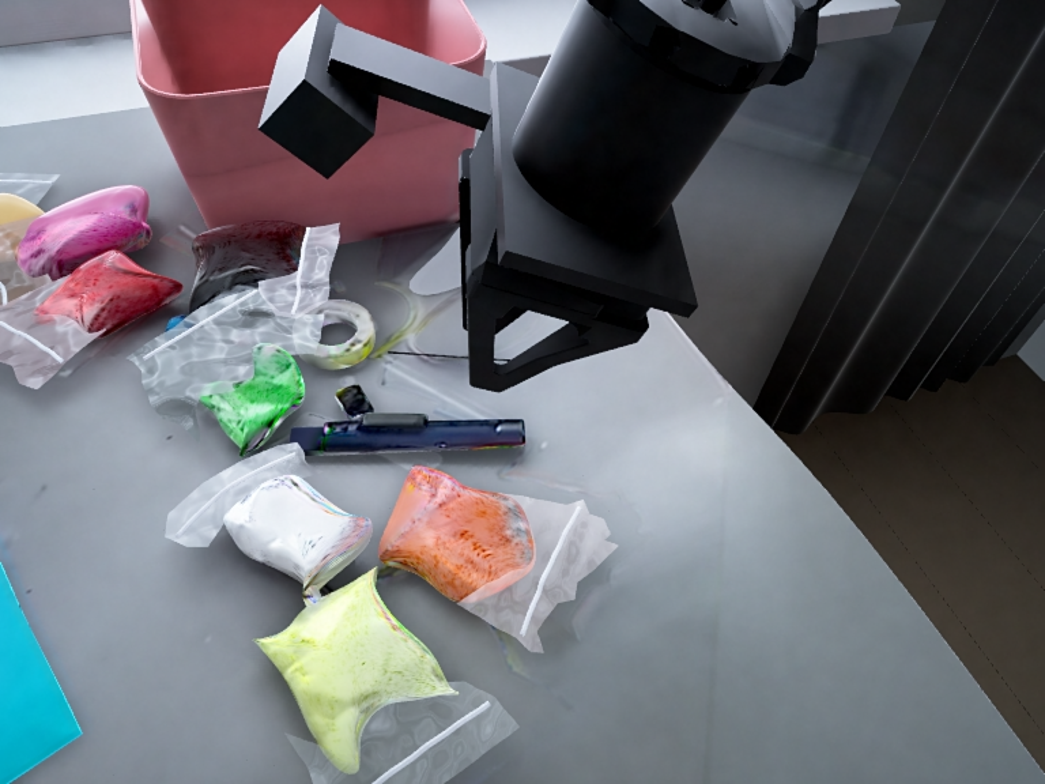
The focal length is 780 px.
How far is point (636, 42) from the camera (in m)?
0.210
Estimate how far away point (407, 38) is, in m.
0.503
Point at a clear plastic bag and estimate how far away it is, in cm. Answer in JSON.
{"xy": [214, 340], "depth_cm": 38.8}
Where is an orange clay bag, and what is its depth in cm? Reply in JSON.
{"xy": [500, 583], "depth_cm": 32.2}
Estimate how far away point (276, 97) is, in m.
0.222
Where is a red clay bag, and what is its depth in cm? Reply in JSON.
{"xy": [41, 345], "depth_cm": 38.4}
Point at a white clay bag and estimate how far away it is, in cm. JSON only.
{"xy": [278, 516], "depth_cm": 31.8}
